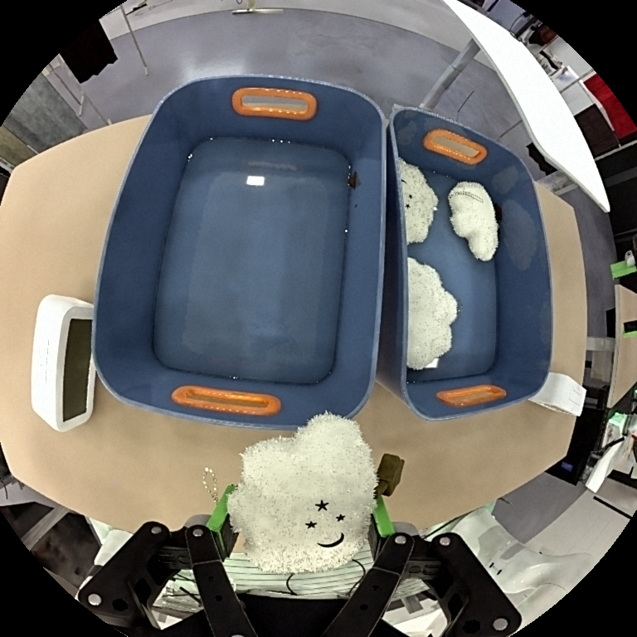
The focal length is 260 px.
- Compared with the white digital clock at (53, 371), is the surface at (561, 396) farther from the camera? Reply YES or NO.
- YES
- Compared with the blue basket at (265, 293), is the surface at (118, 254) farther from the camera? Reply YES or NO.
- NO
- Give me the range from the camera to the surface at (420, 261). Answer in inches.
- 10.0 inches
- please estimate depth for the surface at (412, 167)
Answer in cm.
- 22.5 centimeters
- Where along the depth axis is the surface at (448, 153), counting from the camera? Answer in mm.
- 223 millimeters
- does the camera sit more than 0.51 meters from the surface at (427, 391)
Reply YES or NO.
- NO
